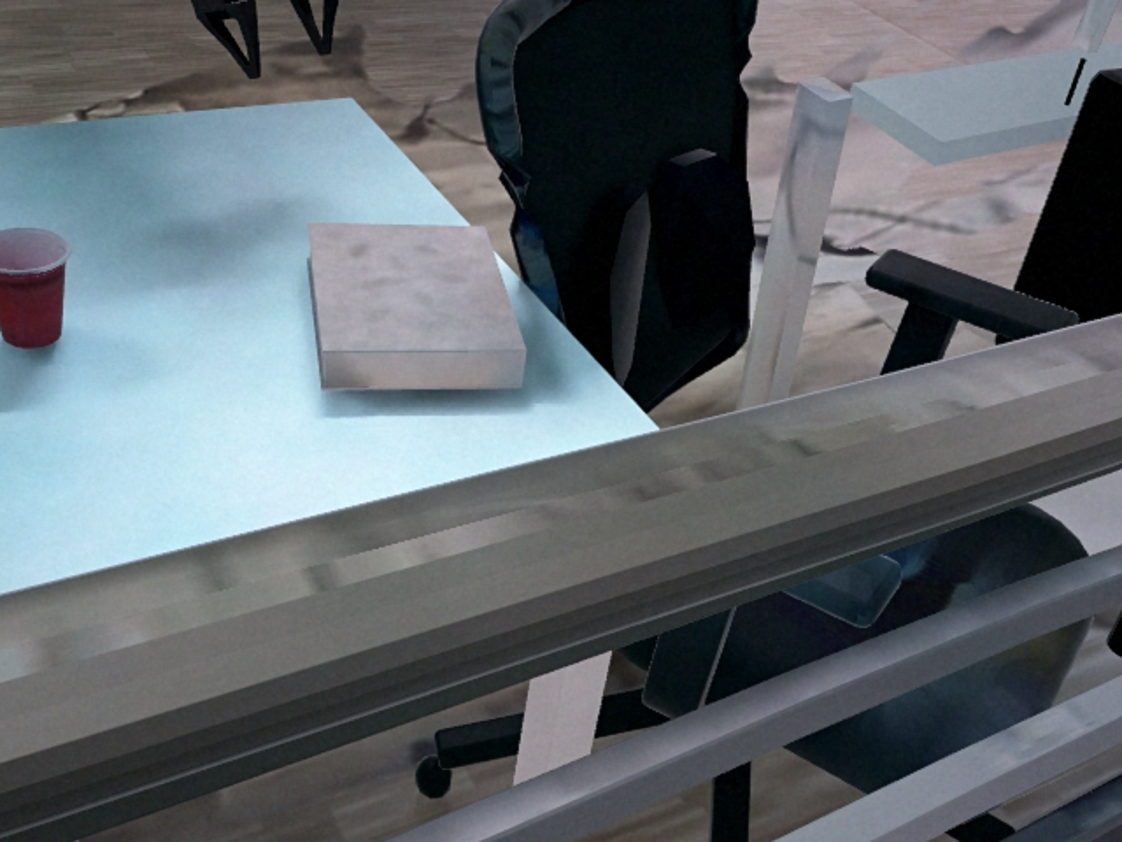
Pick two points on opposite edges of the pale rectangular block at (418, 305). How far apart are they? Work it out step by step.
Physical size ~ 17.4 cm
Edges: (312, 307), (511, 304)
Apparent size = sqrt((511 - 312)**2 + (307 - 304)**2) = 199 px
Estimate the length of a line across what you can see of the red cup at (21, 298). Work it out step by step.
Physical size ~ 10.0 cm
Edges: (21, 226), (21, 349)
Apparent size = 349 - 226 = 123 px
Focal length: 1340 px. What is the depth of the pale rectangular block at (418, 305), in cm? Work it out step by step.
Depth = focal length * physical size / apparent size = 1340 * 17.4 / 199 = 117.2 cm
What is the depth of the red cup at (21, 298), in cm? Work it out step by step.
Depth = focal length * physical size / apparent size = 1340 * 10.0 / 123 = 108.9 cm
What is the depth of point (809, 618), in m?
1.402
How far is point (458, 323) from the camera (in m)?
1.148
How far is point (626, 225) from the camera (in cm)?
136.2
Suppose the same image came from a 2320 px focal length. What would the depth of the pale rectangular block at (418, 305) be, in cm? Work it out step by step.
Depth = focal length * physical size / apparent size = 2320 * 17.4 / 199 = 202.9 cm
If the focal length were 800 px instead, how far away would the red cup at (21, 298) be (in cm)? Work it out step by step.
Depth = focal length * physical size / apparent size = 800 * 10.0 / 123 = 65.0 cm
